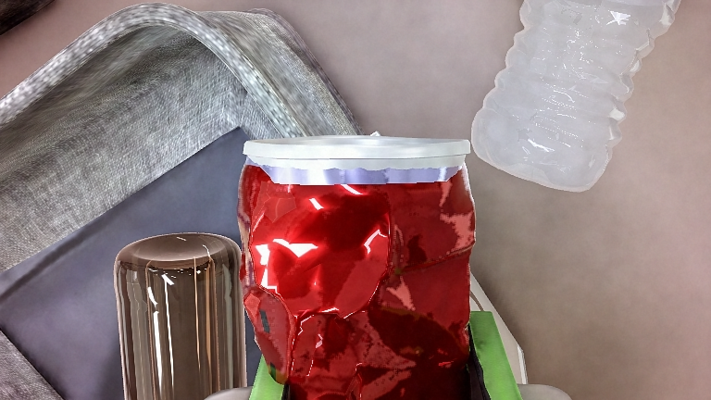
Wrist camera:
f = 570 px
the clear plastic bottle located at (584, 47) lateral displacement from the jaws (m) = right 0.071
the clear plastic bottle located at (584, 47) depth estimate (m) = 0.198
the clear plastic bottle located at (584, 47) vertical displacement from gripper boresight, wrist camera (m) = up 0.069
